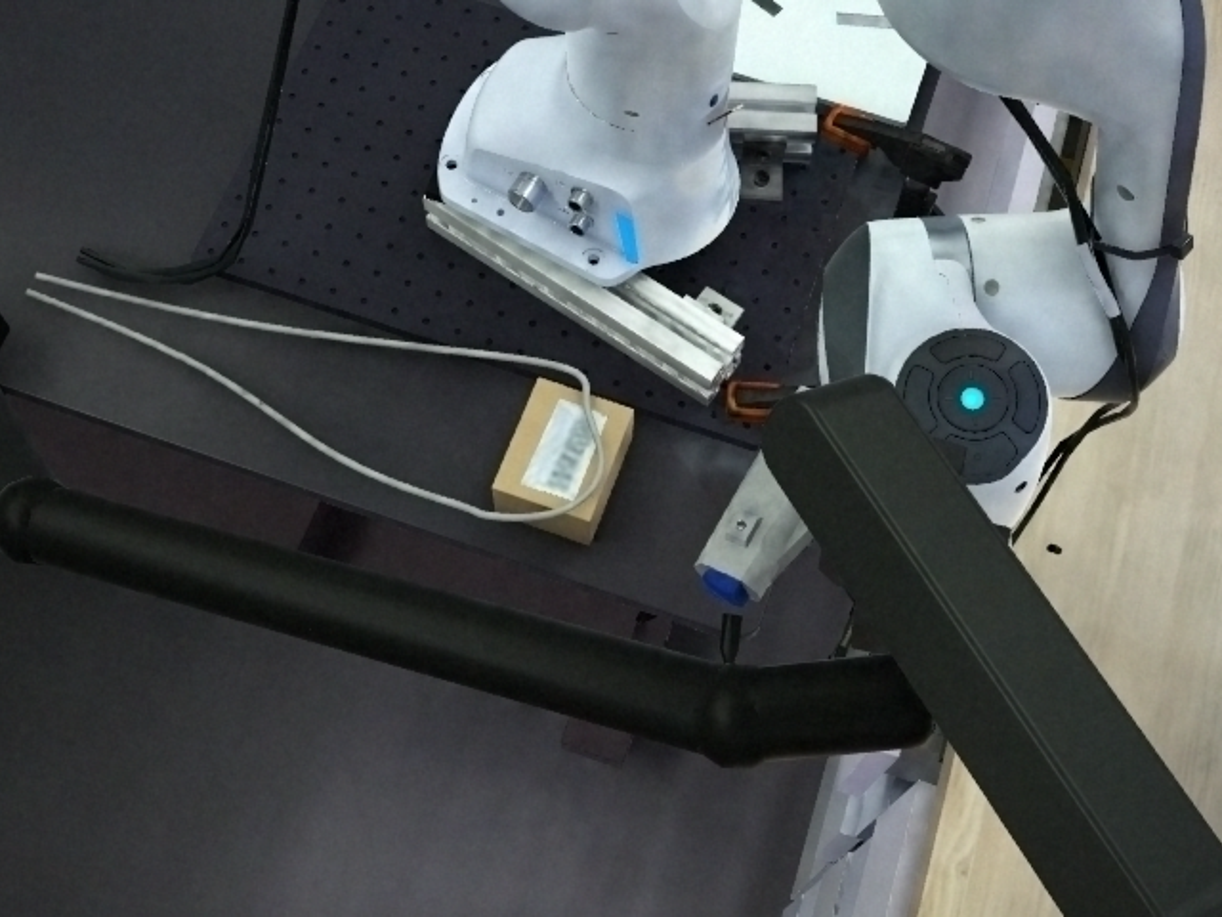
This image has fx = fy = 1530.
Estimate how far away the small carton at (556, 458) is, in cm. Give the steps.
Actual size ≈ 6.3 cm
Edge pixels: (511, 440), (593, 474)
Size in pixels = √((593 - 511)² + (474 - 440)²) = 89 px
Depth = focal length × actual size / size in pixels = 1530 × 6.3 / 89 = 108.3 cm
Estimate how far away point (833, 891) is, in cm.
123.7
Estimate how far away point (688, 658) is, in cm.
45.3
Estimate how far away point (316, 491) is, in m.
1.116
